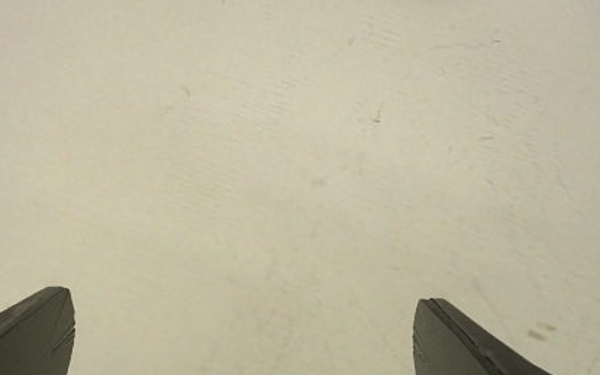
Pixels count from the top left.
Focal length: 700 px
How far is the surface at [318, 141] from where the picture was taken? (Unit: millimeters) 336 mm.
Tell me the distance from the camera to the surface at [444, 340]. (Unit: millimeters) 123 mm.
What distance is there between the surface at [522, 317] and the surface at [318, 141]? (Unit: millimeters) 126 mm.
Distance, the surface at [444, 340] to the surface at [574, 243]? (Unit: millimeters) 247 mm.
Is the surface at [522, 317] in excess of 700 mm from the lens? No.
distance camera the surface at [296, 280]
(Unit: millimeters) 315 mm.
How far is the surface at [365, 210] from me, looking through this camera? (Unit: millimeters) 330 mm.
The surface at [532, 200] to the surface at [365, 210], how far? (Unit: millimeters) 85 mm.
